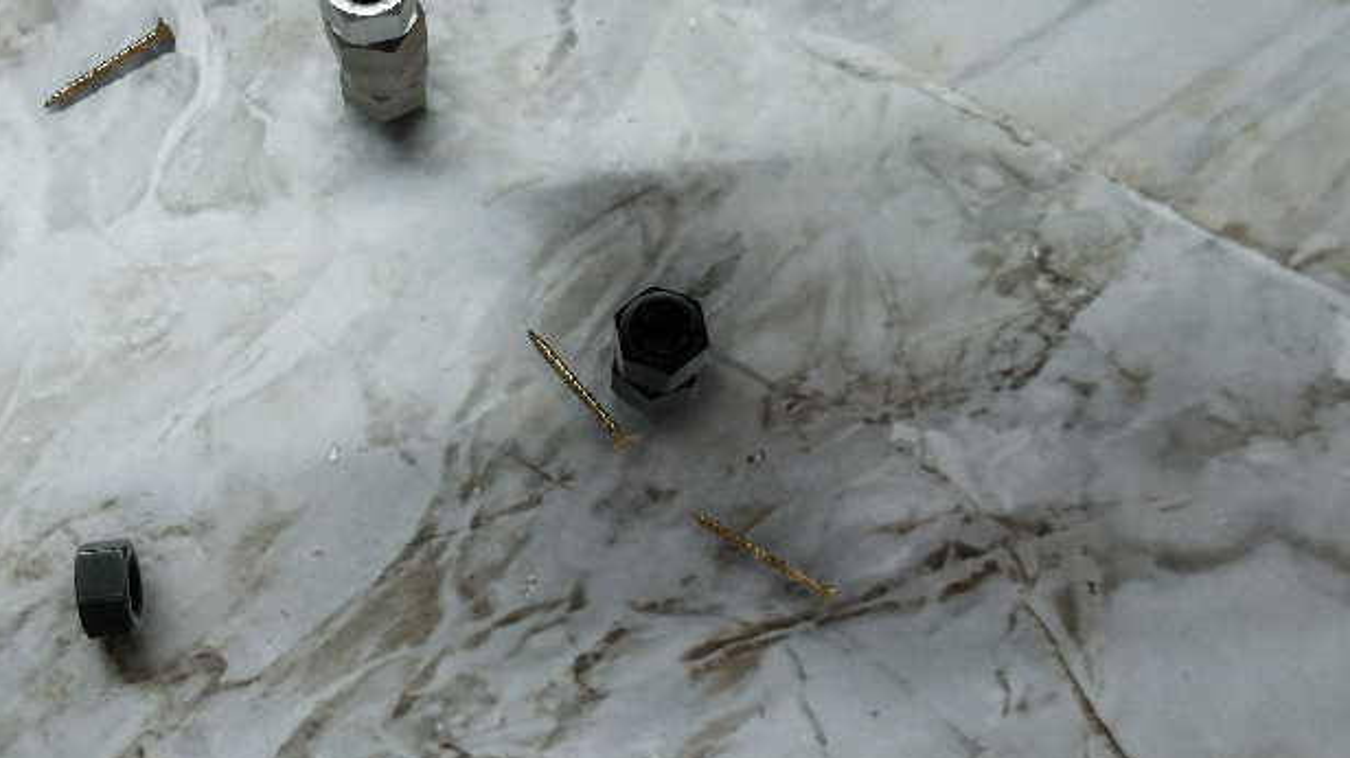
What gripper opening do I need for the black nut at [682, 314], in centimetres? 2 centimeters
Report the depth value at the thin brass screw at [814, 586]. (in centimetres) 44 centimeters
